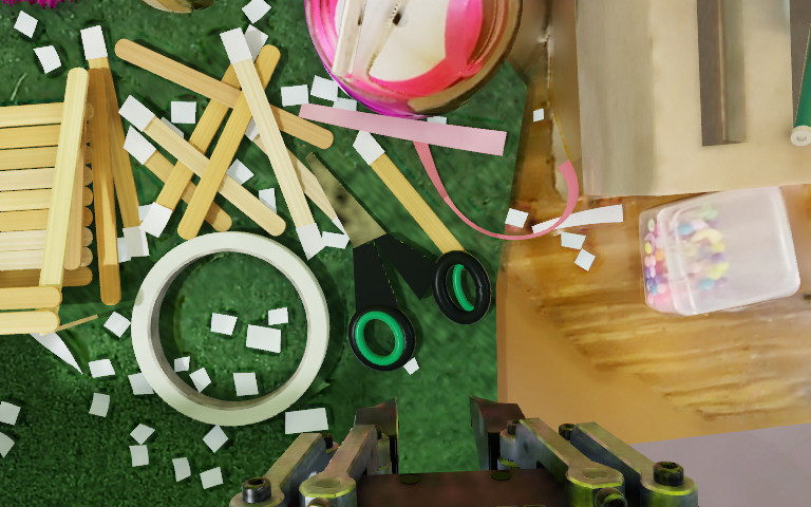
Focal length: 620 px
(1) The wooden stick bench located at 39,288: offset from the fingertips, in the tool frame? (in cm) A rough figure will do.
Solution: left 17 centimetres, then up 4 centimetres, then forward 5 centimetres
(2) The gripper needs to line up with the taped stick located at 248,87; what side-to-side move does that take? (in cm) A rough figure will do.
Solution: left 9 centimetres
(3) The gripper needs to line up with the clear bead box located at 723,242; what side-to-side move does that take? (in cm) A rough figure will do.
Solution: right 14 centimetres
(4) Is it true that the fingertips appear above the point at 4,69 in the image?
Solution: no
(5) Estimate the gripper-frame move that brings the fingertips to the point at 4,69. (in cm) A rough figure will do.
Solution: left 21 centimetres, then up 14 centimetres, then forward 9 centimetres
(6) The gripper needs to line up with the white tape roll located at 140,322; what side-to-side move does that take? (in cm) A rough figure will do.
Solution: left 14 centimetres
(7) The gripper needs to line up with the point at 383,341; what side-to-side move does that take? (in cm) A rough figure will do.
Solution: left 2 centimetres
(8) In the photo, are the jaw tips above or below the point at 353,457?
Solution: above
